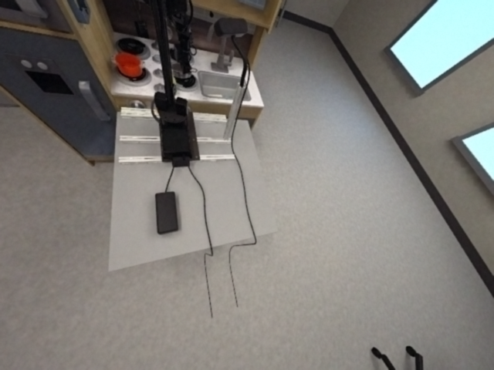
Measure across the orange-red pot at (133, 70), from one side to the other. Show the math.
True size ≈ 9.1 cm
Edge pixels: (121, 72), (131, 53)
Size in pixels = √((131 - 121)² + (72 - 53)²) = 21 px
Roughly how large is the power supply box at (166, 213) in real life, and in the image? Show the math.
True size ≈ 12.9 cm
Edge pixels: (164, 192), (168, 233)
Size in pixels = √((168 - 164)² + (233 - 192)²) = 41 px
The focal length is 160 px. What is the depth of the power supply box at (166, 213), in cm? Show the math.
Depth = focal length × true size / size in pixels = 160 × 12.9 / 41 = 50.3 cm
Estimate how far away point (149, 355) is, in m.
0.794
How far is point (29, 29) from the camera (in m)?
0.425
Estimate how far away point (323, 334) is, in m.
1.087
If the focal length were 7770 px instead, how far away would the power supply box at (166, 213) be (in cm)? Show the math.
Depth = focal length × true size / size in pixels = 7770 × 12.9 / 41 = 2444.7 cm
